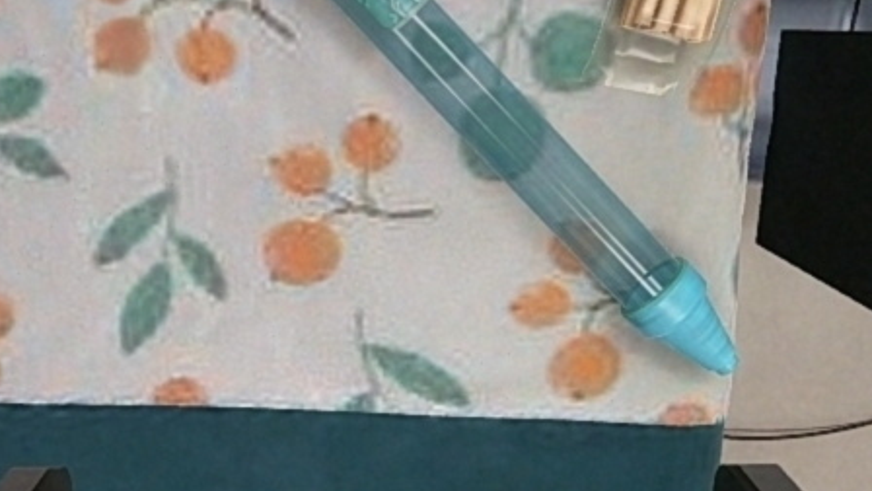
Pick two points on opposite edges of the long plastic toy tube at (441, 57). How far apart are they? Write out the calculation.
Physical size ≈ 2.6 cm
Edges: (412, 86), (466, 34)
Apparent size = √((466 − 412)² + (86 − 34)²) = 75 px
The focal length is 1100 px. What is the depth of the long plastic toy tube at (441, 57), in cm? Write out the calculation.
Depth = focal length × physical size ÷ apparent size = 1100 × 2.6 ÷ 75 = 38.1 cm
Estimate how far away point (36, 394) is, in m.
0.45
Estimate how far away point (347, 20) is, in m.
0.41
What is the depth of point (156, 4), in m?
0.41
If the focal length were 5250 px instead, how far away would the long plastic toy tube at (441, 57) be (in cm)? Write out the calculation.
Depth = focal length × physical size ÷ apparent size = 5250 × 2.6 ÷ 75 = 182.0 cm
